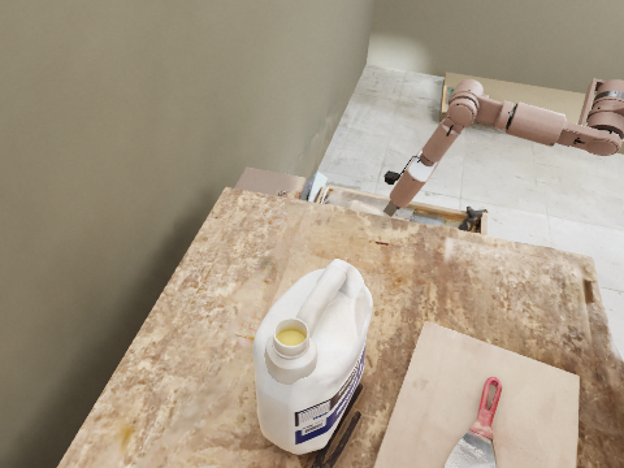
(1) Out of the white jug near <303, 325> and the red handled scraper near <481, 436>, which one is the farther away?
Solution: The red handled scraper.
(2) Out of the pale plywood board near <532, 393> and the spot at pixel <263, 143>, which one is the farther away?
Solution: The spot at pixel <263, 143>.
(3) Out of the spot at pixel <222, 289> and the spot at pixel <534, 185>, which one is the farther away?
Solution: The spot at pixel <534, 185>.
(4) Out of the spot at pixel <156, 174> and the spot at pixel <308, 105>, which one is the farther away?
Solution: The spot at pixel <308, 105>.
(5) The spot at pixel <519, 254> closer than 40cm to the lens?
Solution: no
